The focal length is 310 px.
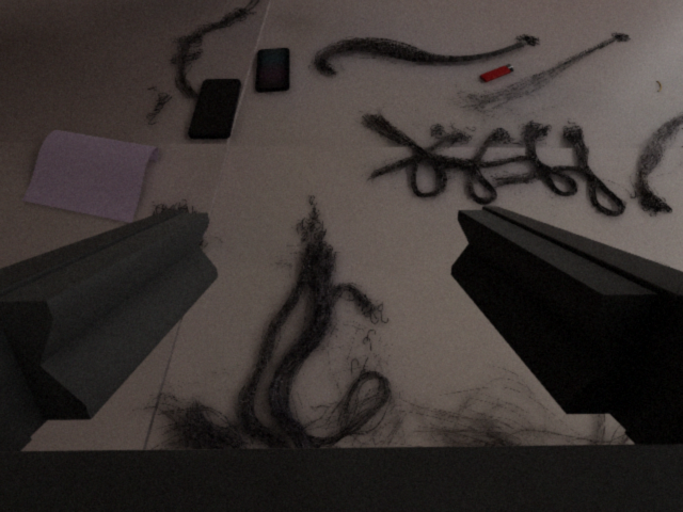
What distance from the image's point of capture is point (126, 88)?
0.66m

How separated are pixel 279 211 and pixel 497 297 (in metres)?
0.47

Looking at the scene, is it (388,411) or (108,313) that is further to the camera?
(388,411)

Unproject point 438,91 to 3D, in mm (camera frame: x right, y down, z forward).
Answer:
(199, -340, 650)

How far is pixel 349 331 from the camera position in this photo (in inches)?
16.99

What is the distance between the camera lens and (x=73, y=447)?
14.77 inches

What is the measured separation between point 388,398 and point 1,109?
0.93 meters

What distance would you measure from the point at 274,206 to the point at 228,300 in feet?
0.56

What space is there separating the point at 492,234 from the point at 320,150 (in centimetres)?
53.7

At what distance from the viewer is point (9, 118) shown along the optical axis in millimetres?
631

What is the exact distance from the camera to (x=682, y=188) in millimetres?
521

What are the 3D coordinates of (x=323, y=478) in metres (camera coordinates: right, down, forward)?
(-0.001, 0.013, 0.019)

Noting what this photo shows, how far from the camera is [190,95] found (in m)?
0.65

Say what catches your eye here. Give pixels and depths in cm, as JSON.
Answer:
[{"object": "black phone", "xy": [207, 110], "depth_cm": 61.5}]

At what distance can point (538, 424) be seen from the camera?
37.9 cm

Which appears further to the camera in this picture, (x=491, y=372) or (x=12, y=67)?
(x=12, y=67)

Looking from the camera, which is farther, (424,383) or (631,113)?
(631,113)

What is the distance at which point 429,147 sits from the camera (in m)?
0.56
